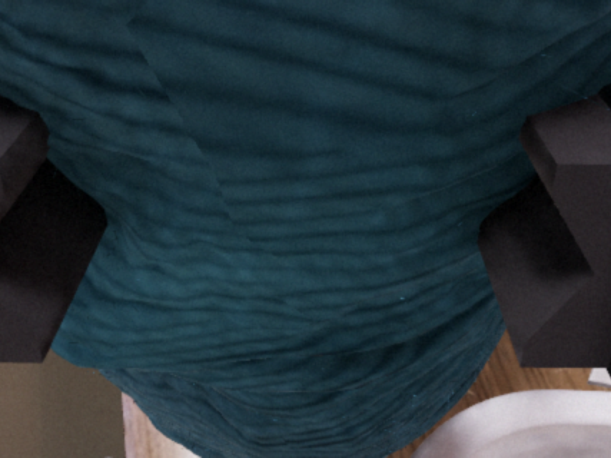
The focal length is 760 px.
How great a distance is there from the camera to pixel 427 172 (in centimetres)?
6.7

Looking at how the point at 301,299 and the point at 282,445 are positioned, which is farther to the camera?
the point at 282,445

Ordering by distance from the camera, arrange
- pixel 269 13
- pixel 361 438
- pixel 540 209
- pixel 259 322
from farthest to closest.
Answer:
pixel 361 438 > pixel 259 322 > pixel 540 209 > pixel 269 13

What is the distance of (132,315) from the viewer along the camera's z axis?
94mm

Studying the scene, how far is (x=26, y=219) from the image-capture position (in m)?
0.071

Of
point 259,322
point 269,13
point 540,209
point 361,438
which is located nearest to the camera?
point 269,13

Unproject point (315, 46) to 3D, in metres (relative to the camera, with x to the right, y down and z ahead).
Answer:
(0.001, -0.013, 0.054)

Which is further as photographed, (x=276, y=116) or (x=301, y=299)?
(x=301, y=299)

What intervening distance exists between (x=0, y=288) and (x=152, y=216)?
0.63 inches

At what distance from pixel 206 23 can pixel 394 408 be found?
0.092 meters

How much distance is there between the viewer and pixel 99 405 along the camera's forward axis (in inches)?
54.96

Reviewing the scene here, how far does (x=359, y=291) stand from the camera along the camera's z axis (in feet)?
0.281

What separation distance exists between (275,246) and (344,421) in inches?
2.27

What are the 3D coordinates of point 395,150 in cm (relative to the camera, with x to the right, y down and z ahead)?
(0.8, -0.7, 6.4)

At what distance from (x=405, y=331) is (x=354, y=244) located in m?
0.026

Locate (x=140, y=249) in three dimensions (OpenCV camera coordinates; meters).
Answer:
(-0.017, 0.002, 0.081)

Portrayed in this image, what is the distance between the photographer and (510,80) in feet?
0.197

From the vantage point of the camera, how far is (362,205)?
2.80 inches

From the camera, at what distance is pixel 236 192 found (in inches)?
2.74

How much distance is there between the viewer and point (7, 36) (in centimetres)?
5.6

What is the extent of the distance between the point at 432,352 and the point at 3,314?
2.59 inches

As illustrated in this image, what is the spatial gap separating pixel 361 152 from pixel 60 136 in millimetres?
26

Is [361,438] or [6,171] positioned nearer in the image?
[6,171]
